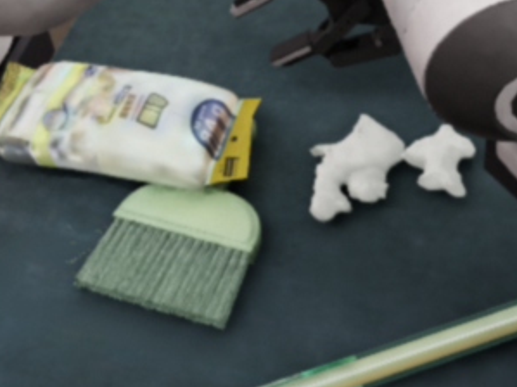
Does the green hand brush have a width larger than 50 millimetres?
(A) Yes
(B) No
(A)
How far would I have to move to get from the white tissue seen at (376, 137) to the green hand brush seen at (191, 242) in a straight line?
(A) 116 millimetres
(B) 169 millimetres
(B)
